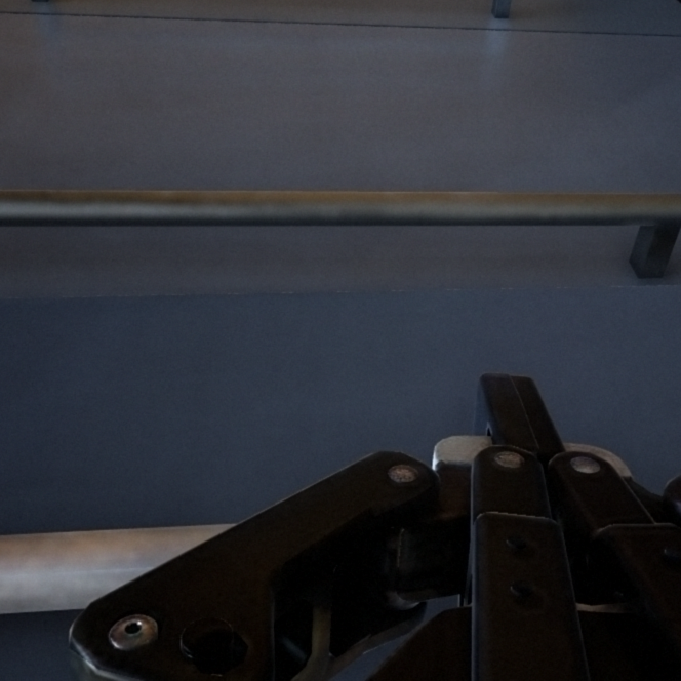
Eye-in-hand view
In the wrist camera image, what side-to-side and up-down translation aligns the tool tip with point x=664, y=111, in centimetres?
right: 13.8, up: 5.0
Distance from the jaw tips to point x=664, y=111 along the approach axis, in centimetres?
29.0
